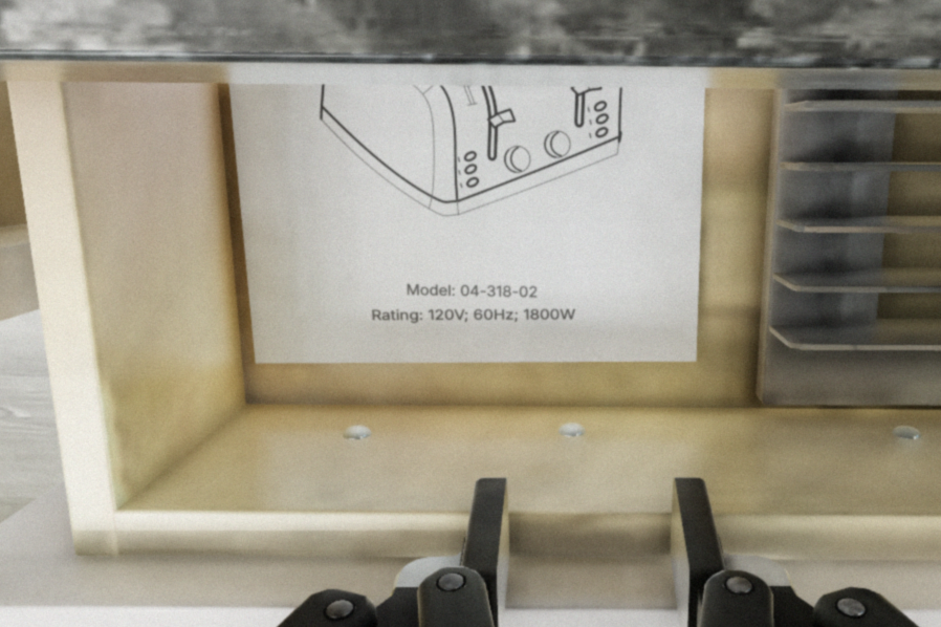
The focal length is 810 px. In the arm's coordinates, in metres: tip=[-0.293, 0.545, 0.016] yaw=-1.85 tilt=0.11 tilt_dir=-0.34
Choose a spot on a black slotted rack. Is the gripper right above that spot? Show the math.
Black slotted rack: pixel (840, 147)
Where the gripper would land: (584, 429)
Gap right in the image ≈ 0.076 m
Gap up in the image ≈ 0.083 m
Image right, in the arm's axes = (cos(yaw), sin(yaw)) = (cos(-1.85), sin(-1.85)) = (-0.276, -0.961)
Image up, in the arm's axes = (-sin(yaw), cos(yaw)) = (0.961, -0.276)
Move = gap right × image right + gap up × image up = 0.076 × (-0.276, -0.961) + 0.083 × (0.961, -0.276) = (0.059, -0.096) m
Target = tip + move = (-0.293, 0.545) + (0.059, -0.096) = (-0.234, 0.449) m
Distance to move = √(0.059² + (-0.096)²) = 0.113 m
Lined up (within 0.02 m)? 0.113 ≥ 0.02, so no
